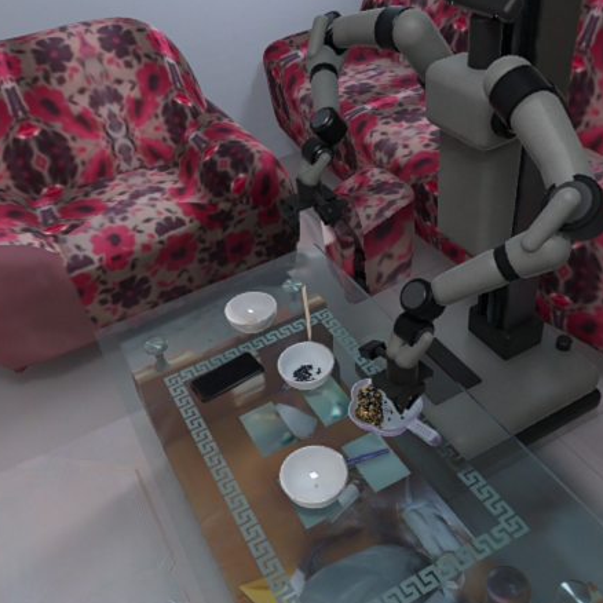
How much more distant from the viewpoint is the spot at (212, 373) than the flower shaped dish at (421, 428)? Round it. Tell me briefly.
Answer:
Estimated 0.2 meters.
Given the black phone at (201, 386) and the white bowl at (332, 468), return the one farther from the camera. Tell me briefly.
Answer:
That's the black phone.
What depth does the camera see the mixed beans at (369, 401) at? Round it. Tell me briefly.
Answer:
Close to 1.3 meters.
Estimate how far from the lens the spot at (315, 80) is. Round it. Tell me briefly.
Answer:
The camera is 1.4 meters from the spot at (315, 80).
Depth of the spot at (566, 384) from the viewer? Round it. Tell me briefly.
Answer:
Close to 1.6 meters.
